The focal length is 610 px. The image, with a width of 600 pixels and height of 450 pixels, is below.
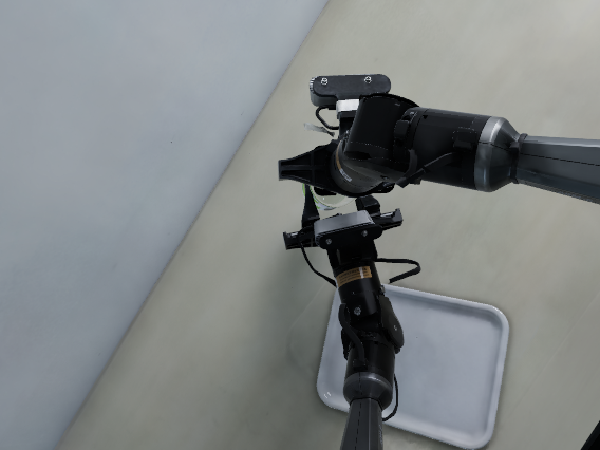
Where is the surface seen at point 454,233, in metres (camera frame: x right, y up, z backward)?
(0.230, -0.013, -0.914)

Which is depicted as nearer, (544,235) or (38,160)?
(38,160)

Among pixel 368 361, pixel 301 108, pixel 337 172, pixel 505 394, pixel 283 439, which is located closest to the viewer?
pixel 337 172

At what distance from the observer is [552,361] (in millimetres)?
829

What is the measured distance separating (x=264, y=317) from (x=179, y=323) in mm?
172

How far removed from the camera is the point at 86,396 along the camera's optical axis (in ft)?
3.773

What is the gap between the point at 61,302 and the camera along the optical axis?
0.968 meters

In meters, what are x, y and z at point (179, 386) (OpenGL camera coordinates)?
(-0.209, -0.278, -1.069)

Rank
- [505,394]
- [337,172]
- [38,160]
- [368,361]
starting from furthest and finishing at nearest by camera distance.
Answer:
[505,394] → [38,160] → [368,361] → [337,172]

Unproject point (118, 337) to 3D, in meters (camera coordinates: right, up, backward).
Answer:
(-0.333, -0.206, -1.132)

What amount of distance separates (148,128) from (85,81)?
0.473 ft

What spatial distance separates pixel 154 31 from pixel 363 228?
1.297ft

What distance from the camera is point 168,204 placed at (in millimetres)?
1041

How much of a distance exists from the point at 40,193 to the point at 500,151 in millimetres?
630

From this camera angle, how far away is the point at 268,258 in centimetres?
104.0

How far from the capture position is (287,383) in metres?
0.984

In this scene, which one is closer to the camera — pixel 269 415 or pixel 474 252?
pixel 474 252

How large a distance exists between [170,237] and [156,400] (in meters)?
0.286

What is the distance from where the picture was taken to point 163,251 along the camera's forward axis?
1099 millimetres

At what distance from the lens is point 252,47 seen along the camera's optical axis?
996mm

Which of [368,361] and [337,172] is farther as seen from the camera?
[368,361]

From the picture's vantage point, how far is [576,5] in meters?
0.897

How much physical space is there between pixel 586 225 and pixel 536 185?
45.9 cm
